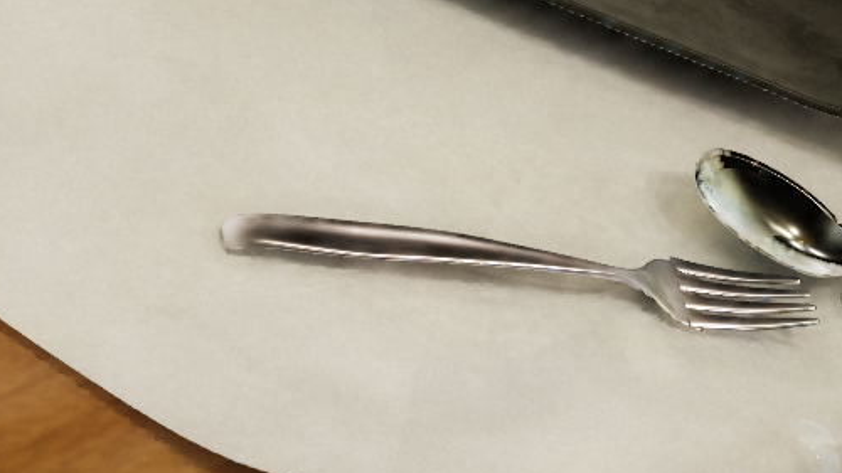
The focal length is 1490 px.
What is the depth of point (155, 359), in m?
0.38
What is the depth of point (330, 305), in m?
0.41
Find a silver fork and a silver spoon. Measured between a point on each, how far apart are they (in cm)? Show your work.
Silver fork: pixel (666, 290), depth ~ 44.8 cm
Silver spoon: pixel (785, 234), depth ~ 48.4 cm
Difference in the image plane ~ 4.9 cm
Depth difference = 48.4 - 44.8 = 3.6 cm
Total distance = sqrt(difference in the image plane**2 + depth difference**2) = sqrt(4.9**2 + 3.6**2) = 6.1 cm
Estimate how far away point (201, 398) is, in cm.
37.2
